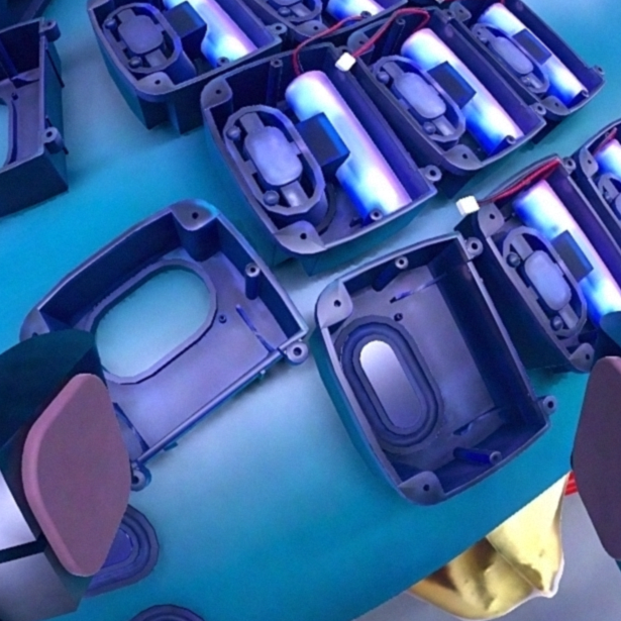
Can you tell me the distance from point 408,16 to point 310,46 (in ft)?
0.169

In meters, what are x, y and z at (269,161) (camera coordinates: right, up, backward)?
(-0.014, 0.048, -0.147)

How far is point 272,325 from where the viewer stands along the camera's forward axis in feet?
0.536

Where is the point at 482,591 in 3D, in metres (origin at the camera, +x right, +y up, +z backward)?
(0.217, -0.369, -0.508)

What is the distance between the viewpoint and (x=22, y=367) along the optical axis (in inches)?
2.97

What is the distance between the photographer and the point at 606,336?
0.073 metres

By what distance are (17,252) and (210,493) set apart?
0.116 m

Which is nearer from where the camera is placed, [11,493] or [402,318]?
[11,493]

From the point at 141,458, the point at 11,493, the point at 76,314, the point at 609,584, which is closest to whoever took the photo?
the point at 11,493

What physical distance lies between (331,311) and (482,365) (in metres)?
0.067

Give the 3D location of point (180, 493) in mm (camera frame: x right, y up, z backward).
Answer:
(-45, -62, -149)

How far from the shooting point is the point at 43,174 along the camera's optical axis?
0.147 m

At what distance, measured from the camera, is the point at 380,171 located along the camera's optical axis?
0.158 meters

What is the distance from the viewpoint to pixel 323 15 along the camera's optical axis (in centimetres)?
19.8

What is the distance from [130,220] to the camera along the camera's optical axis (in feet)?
0.547

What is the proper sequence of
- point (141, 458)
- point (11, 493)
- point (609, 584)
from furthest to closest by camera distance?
point (609, 584), point (141, 458), point (11, 493)

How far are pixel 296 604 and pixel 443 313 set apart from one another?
121mm

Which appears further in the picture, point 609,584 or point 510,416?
point 609,584

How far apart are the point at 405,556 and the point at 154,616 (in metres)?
0.093

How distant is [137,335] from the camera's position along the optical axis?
15.9 centimetres

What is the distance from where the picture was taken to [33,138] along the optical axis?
166mm

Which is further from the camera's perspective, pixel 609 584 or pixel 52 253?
pixel 609 584

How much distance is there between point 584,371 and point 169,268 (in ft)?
0.498
